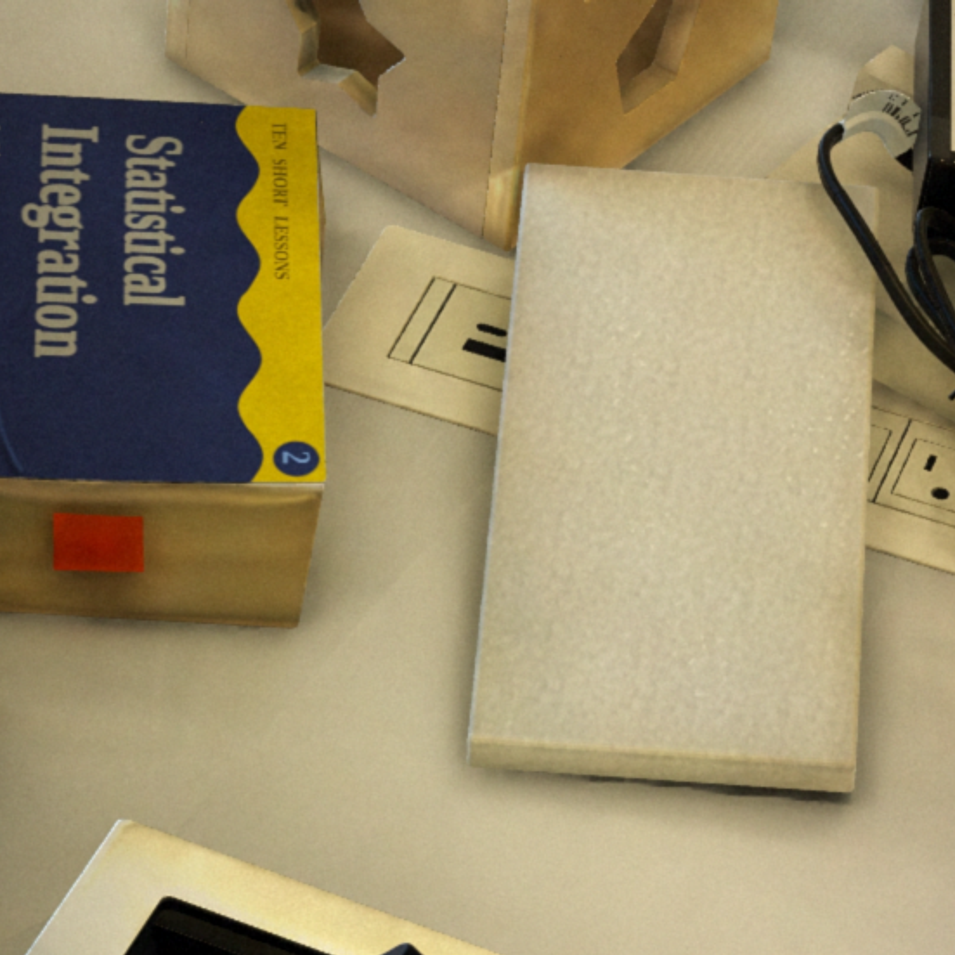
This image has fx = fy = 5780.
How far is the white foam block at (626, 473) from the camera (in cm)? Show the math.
Actual size ≈ 10.7 cm
Edges: (495, 464), (868, 490)
Apparent size = sqrt((868 - 495)^2 + (490 - 464)^2) = 374 px
Depth = focal length * actual size / apparent size = 5780 * 10.7 / 374 = 165.4 cm
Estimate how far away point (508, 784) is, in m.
1.597
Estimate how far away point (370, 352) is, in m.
1.723
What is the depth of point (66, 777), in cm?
158.0
